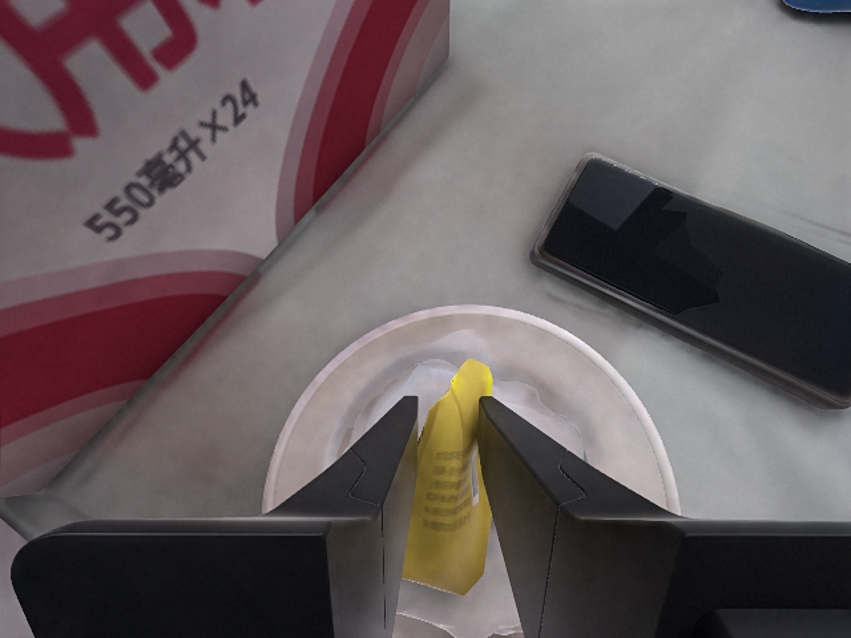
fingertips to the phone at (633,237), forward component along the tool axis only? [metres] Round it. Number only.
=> 0.11
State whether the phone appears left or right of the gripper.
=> right
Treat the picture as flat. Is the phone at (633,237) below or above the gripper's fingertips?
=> above
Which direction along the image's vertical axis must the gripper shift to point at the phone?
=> up
